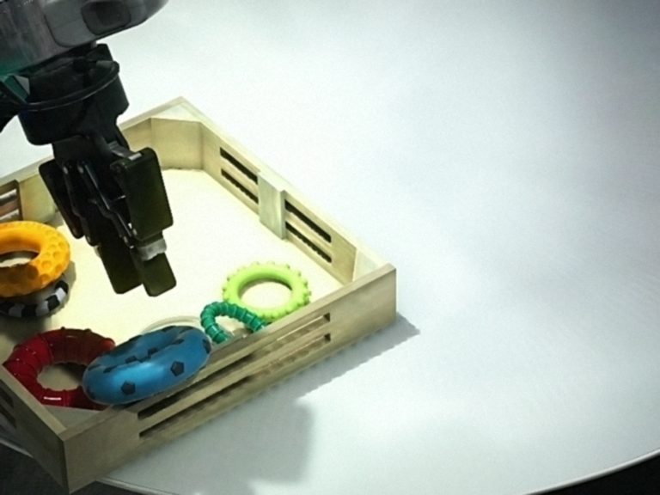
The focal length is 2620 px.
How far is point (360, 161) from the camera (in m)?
2.143
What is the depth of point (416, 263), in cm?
204.2
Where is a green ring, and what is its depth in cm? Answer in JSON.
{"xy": [205, 316], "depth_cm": 193.3}
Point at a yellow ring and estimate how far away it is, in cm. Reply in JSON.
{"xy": [33, 275], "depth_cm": 199.0}
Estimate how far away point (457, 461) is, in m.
1.873
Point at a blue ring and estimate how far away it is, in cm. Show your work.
Location: (115, 384)
Opposite edges: (82, 384), (210, 346)
Size in the image = √((210 − 82)² + (384 − 346)²) = 134 px
Physical size ≈ 9.4 cm
Distance from the camera = focal length × physical size / size in the image = 2620 × 9.4 / 134 = 183.8 cm
